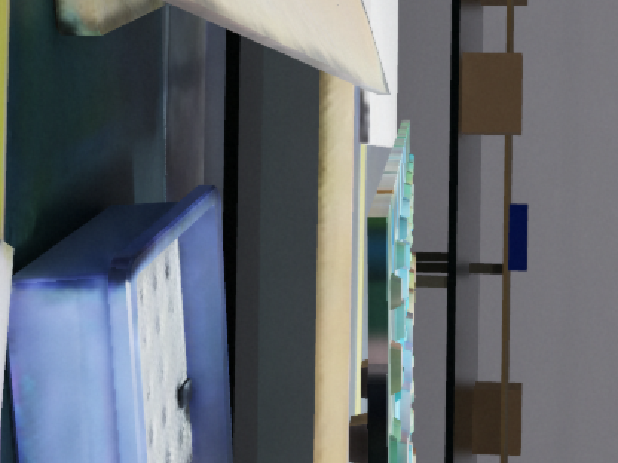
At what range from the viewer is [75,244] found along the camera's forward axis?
2.292 ft

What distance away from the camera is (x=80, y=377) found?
64.6 centimetres

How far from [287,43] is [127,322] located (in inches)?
18.40

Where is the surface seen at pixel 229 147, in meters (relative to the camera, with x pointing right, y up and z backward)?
(-0.072, 0.077, -1.117)

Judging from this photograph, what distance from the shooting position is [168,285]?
0.758 meters

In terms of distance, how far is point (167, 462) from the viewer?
765 mm

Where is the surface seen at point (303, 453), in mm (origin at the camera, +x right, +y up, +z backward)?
(-5, -262, -1455)

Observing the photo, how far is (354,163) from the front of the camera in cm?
81.7

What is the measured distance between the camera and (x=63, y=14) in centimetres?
69.5

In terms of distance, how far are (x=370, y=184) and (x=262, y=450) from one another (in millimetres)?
438

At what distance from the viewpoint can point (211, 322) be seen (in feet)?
2.616

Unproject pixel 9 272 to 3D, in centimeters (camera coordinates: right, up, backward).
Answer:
(-15.0, -2.0, -63.2)

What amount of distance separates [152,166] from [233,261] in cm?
25.8

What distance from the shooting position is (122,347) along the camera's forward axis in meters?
0.628

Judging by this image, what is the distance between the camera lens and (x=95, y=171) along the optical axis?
770mm
